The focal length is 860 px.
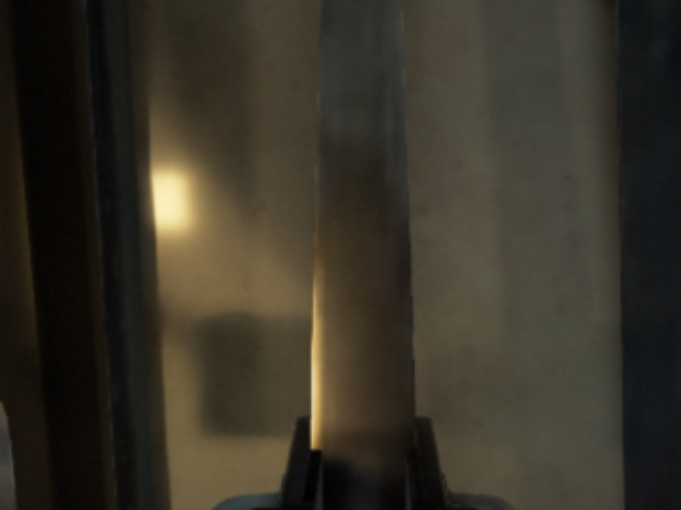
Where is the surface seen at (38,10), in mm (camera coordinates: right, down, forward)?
(-55, -45, 159)

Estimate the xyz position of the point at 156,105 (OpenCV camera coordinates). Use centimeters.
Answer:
(-4.2, -3.4, 20.1)

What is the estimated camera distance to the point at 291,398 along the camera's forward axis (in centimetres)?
21.6

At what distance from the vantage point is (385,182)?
0.523 feet

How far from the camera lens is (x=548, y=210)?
0.205 metres

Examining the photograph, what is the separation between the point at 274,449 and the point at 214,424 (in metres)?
0.016

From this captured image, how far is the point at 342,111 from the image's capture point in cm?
15.9

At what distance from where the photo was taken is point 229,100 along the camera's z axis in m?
0.200

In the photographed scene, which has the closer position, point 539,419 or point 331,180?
point 331,180

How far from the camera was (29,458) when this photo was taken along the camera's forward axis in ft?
0.563

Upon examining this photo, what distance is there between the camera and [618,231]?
0.676 feet

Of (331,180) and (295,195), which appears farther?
(295,195)

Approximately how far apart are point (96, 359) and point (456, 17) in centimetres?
10.9

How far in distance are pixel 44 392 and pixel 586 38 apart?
14.0 centimetres

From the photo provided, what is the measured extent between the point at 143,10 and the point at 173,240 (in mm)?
53

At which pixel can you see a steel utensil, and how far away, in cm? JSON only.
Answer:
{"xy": [378, 377], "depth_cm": 16.0}

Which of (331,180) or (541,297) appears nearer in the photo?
(331,180)

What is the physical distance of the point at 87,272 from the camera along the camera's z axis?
177 mm
